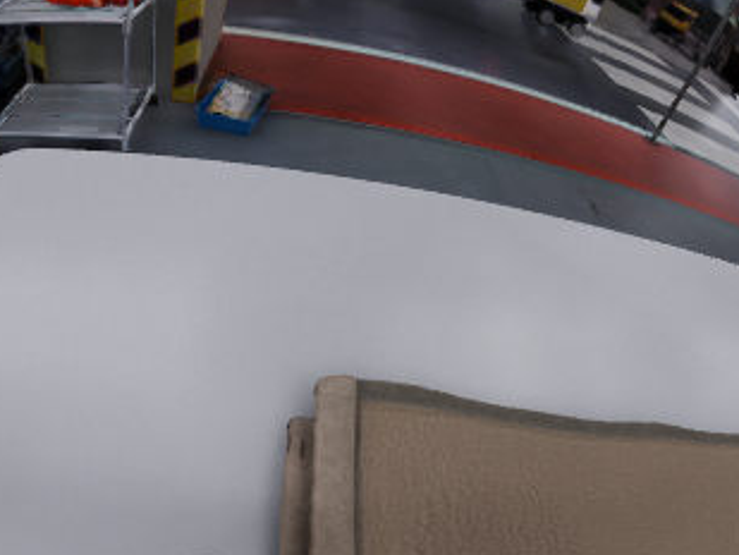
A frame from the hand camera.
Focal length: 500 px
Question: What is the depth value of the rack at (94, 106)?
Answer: 1.550 m

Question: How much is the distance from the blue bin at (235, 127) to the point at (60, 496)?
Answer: 1.714 m

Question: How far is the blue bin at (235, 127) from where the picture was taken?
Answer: 1.712 m

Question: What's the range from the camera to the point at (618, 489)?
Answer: 0.210 m

